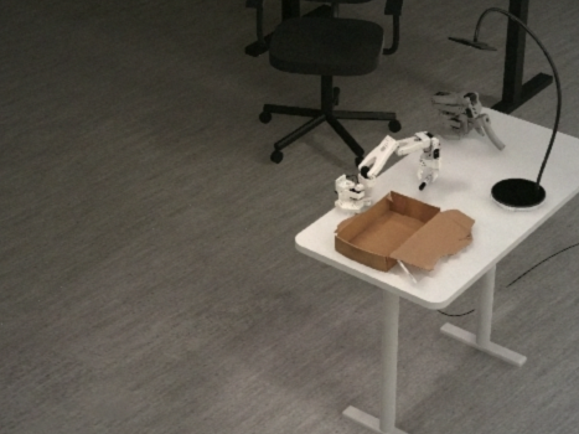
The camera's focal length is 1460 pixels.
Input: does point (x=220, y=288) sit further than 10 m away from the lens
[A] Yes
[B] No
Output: B
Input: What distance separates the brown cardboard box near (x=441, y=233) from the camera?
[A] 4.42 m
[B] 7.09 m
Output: A
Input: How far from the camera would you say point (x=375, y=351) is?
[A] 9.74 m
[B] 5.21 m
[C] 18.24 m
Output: B
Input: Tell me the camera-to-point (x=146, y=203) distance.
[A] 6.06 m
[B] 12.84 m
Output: A
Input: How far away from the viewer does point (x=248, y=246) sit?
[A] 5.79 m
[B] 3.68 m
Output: A
